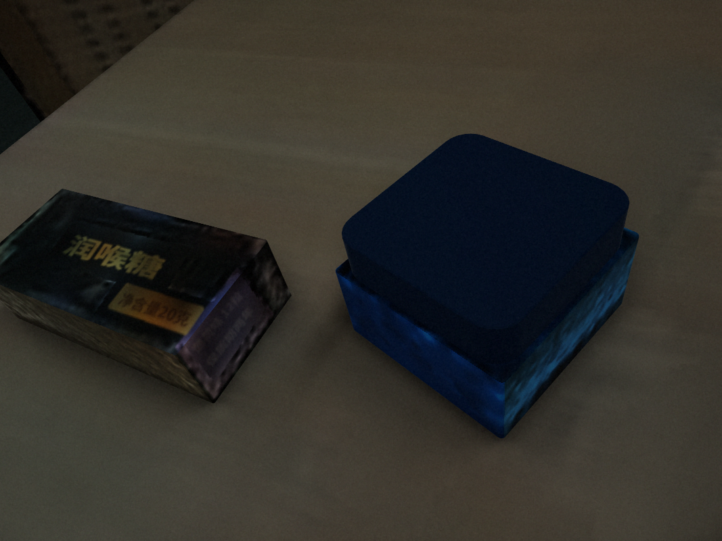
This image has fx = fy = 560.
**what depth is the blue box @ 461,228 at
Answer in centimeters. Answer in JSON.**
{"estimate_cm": 15.3}

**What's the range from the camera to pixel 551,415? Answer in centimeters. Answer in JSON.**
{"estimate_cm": 16.3}

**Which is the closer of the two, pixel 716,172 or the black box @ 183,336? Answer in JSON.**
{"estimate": "black box @ 183,336"}

